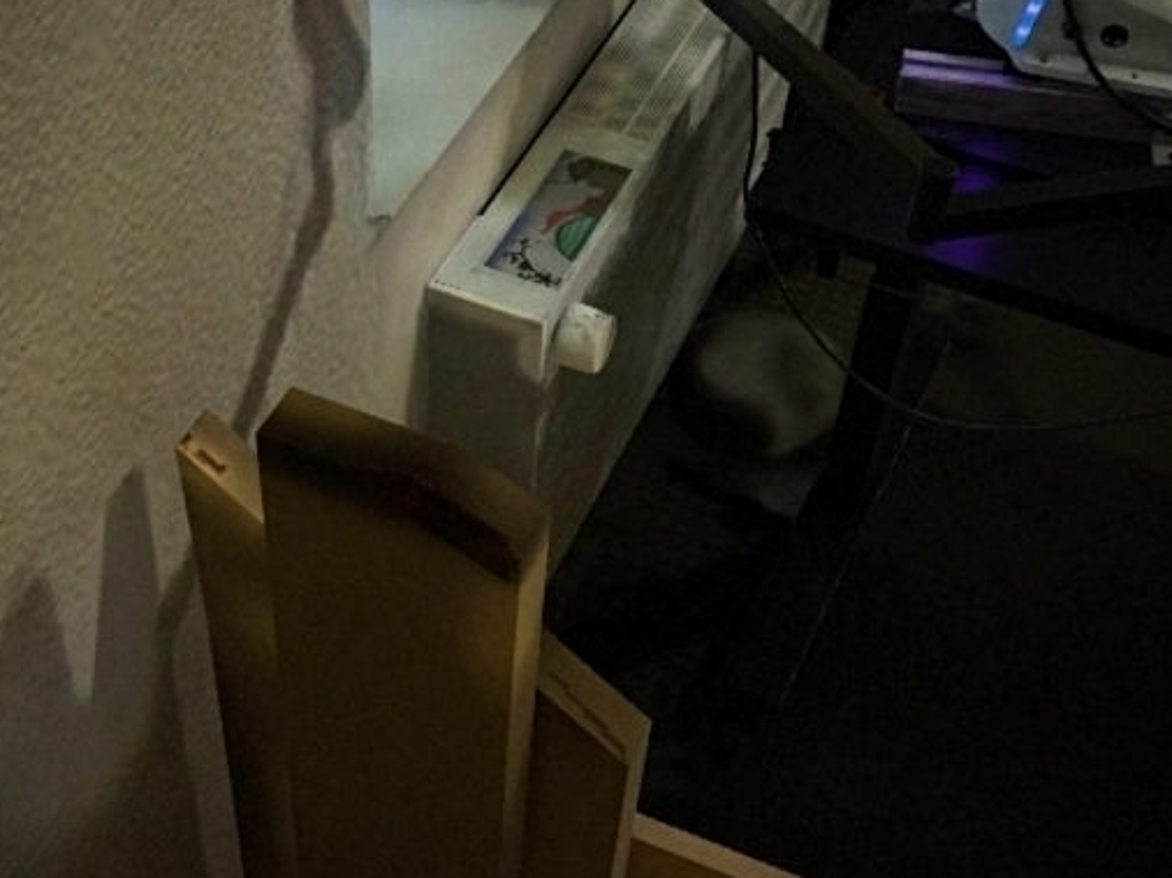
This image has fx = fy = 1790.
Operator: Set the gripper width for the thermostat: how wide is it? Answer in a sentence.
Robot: That'd be about 0.2 ft.
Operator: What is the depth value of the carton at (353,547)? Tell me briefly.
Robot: 3.6 ft.
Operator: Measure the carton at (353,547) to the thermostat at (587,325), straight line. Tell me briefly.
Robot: Close to 2.1 ft.
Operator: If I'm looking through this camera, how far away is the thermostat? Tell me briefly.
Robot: Maybe 5.5 ft.
